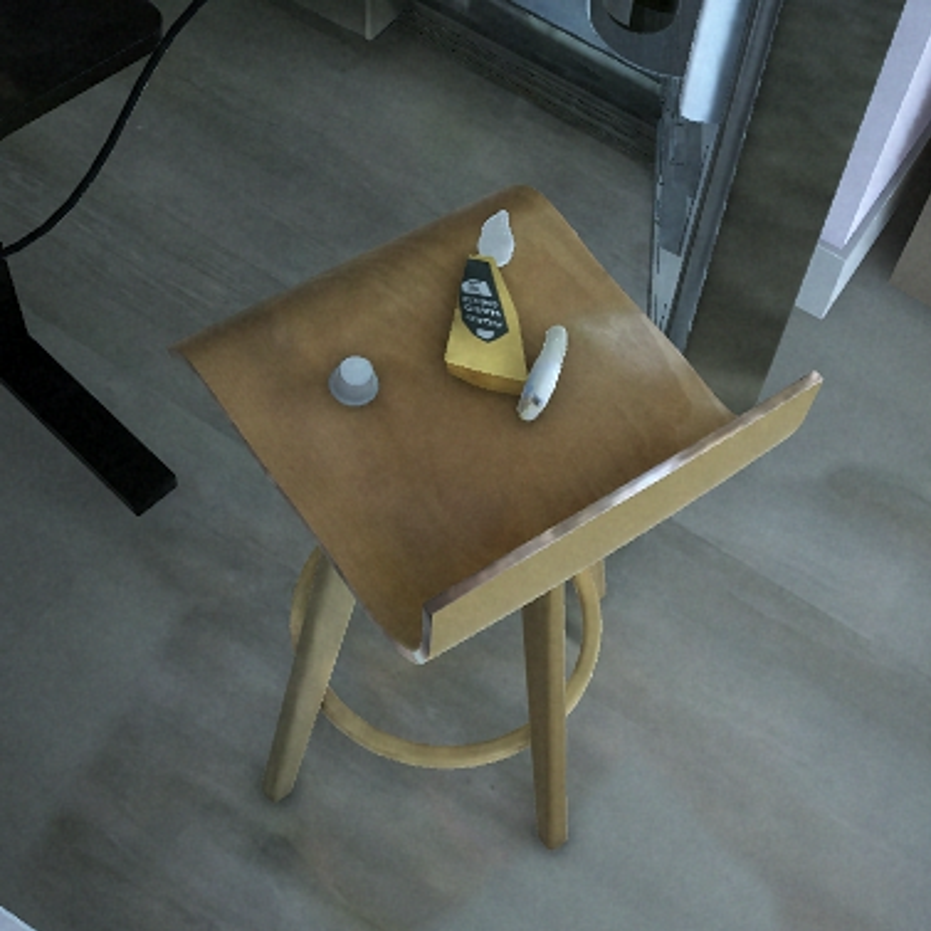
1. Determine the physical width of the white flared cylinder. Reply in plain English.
The white flared cylinder is roughly 4.0 centimetres across.
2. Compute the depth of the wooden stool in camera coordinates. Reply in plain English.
Looking through the camera, the wooden stool is about 112.3 centimetres away.
